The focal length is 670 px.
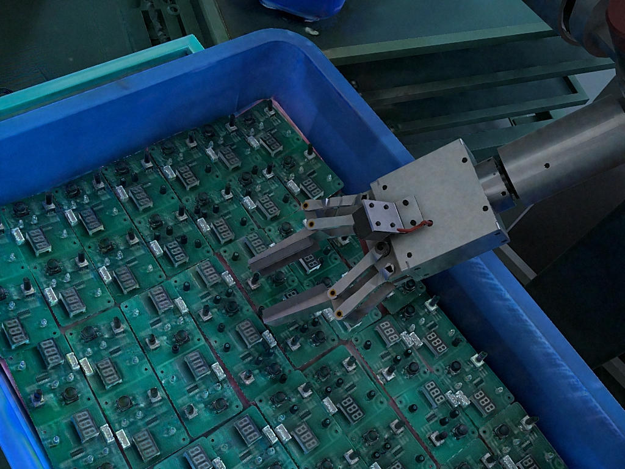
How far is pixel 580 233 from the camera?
4.952 ft

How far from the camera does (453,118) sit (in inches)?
53.27

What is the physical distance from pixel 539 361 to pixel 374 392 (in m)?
0.15

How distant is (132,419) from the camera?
574 millimetres

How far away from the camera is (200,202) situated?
26.83 inches

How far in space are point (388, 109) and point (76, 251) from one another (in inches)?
33.39

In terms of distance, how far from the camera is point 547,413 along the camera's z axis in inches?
24.49

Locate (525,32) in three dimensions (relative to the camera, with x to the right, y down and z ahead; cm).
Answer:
(36.6, -34.7, 115.7)

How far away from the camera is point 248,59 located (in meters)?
0.69

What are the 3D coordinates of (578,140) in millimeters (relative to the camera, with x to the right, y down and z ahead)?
(188, -67, 477)

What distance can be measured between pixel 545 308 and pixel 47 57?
4.065 ft

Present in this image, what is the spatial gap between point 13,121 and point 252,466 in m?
0.36

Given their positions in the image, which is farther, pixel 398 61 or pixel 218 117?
pixel 398 61

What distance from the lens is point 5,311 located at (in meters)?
0.58

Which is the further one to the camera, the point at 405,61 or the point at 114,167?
the point at 405,61

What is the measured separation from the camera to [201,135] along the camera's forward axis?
2.378 ft

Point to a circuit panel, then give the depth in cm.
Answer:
(311, 430), 58.5 cm
